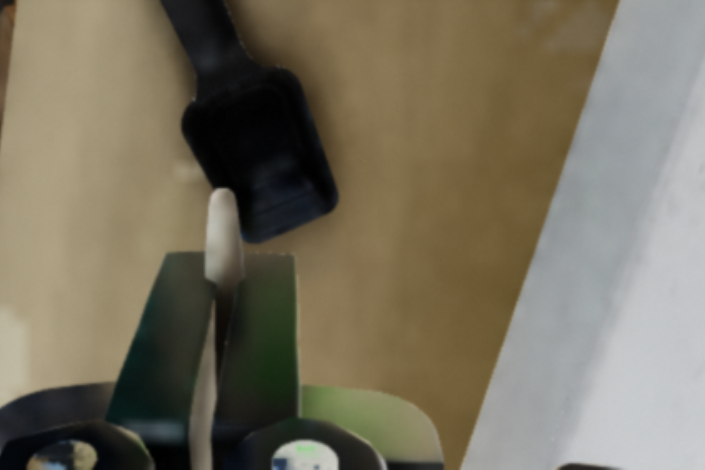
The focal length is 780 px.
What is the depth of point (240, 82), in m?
0.279
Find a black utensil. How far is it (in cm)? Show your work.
Position in the image: (267, 180)
Opposite edges: (181, 126), (301, 84)
Apparent size = √((301 - 181)² + (126 - 84)²) = 127 px
Actual size ≈ 4.5 cm
Depth = focal length · actual size / apparent size = 780 · 4.5 / 127 = 27.6 cm
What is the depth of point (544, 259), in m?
0.179
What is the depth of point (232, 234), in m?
0.085
